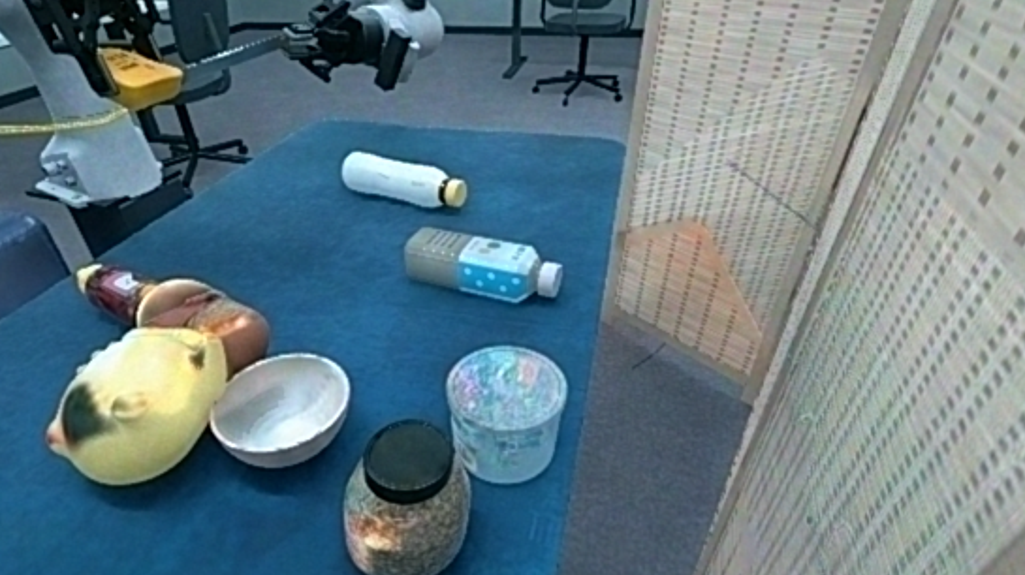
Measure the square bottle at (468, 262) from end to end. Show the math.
True size: about 17.5 cm
Opposite edges: (404, 250), (539, 277)
Size in pixels = sqrt((539 - 404)^2 + (277 - 250)^2) = 138 px
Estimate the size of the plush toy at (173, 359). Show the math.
True size: about 18.8 cm
Opposite edges: (82, 471), (225, 296)
Size in pixels = sqrt((225 - 82)^2 + (471 - 296)^2) = 226 px
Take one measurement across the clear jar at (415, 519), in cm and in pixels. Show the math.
True size: about 8.7 cm
Opposite edges: (344, 524), (467, 517)
Size in pixels = sqrt((467 - 344)^2 + (524 - 517)^2) = 123 px
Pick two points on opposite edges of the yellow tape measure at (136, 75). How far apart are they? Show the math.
True size: about 5.8 cm
Opposite edges: (127, 52), (149, 104)
Size in pixels = sqrt((149 - 127)^2 + (104 - 52)^2) = 56 px
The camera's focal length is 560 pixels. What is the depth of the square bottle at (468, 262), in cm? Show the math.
Depth = focal length * true size / size in pixels = 560 * 17.5 / 138 = 71.0 cm
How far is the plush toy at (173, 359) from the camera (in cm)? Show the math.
Depth = focal length * true size / size in pixels = 560 * 18.8 / 226 = 46.6 cm
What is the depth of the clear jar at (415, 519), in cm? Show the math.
Depth = focal length * true size / size in pixels = 560 * 8.7 / 123 = 39.6 cm
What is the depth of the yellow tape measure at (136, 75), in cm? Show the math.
Depth = focal length * true size / size in pixels = 560 * 5.8 / 56 = 58.0 cm
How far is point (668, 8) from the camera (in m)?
1.251
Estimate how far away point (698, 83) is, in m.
1.268
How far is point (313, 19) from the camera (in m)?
0.784
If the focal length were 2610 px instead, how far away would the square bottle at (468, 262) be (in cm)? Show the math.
Depth = focal length * true size / size in pixels = 2610 * 17.5 / 138 = 331.0 cm
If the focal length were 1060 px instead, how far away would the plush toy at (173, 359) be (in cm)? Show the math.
Depth = focal length * true size / size in pixels = 1060 * 18.8 / 226 = 88.2 cm
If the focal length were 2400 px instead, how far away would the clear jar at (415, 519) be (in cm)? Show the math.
Depth = focal length * true size / size in pixels = 2400 * 8.7 / 123 = 169.8 cm
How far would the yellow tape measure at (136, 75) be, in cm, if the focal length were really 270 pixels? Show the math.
Depth = focal length * true size / size in pixels = 270 * 5.8 / 56 = 28.0 cm
